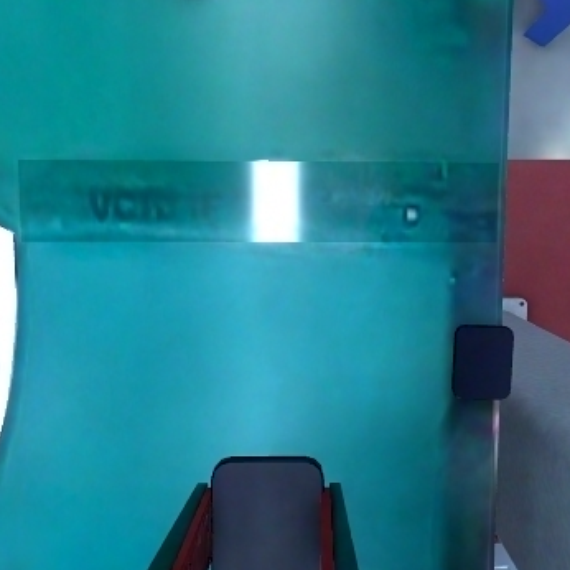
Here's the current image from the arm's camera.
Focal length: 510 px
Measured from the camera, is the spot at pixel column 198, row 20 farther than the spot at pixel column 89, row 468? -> No.
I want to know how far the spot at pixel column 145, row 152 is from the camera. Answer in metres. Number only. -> 0.296
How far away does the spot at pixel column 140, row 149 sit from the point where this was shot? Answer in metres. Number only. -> 0.296
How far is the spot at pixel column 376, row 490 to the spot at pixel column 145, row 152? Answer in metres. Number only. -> 0.245
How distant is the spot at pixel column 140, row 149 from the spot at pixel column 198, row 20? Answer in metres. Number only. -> 0.080
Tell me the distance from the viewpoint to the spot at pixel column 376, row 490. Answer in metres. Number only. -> 0.324
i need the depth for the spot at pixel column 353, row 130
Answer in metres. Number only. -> 0.290
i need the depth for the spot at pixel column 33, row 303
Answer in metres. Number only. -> 0.312
